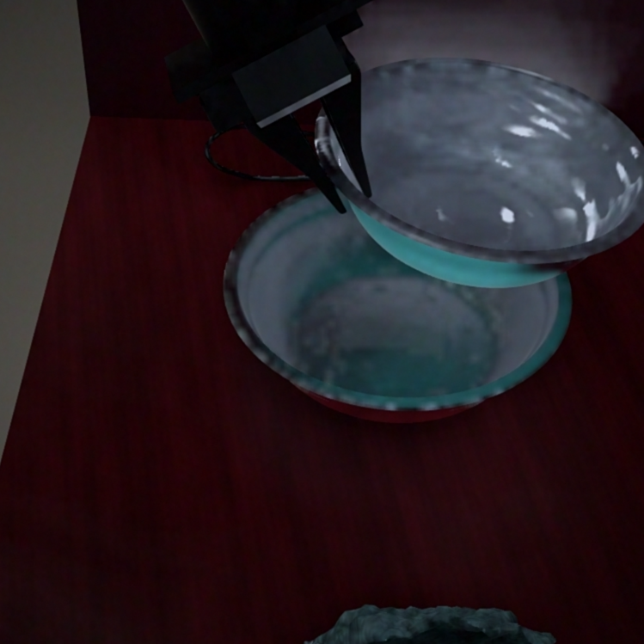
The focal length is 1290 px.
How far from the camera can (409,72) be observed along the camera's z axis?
0.717 m

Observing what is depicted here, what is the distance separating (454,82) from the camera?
72.8cm

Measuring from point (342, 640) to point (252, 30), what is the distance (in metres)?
0.258

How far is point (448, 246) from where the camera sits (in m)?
0.603

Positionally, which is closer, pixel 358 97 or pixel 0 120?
pixel 358 97

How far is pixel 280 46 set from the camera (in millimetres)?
518

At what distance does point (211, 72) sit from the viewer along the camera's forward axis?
1.891 ft

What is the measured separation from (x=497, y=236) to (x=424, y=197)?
47 millimetres

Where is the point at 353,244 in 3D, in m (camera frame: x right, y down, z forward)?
(0.019, -0.046, 0.768)

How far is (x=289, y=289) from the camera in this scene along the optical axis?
0.745 metres

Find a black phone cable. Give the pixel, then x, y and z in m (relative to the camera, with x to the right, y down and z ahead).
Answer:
(207, 147), at (-0.073, -0.112, 0.826)

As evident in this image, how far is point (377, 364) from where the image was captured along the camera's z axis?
71.3 cm

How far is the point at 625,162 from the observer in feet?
2.246

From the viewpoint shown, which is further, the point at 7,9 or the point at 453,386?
the point at 7,9

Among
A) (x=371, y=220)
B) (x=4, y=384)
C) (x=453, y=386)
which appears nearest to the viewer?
(x=371, y=220)

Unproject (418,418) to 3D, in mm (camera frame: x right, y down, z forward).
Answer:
(49, 49, 662)

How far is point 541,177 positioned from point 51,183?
57.50 inches

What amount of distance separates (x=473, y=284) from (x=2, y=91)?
1.777 metres
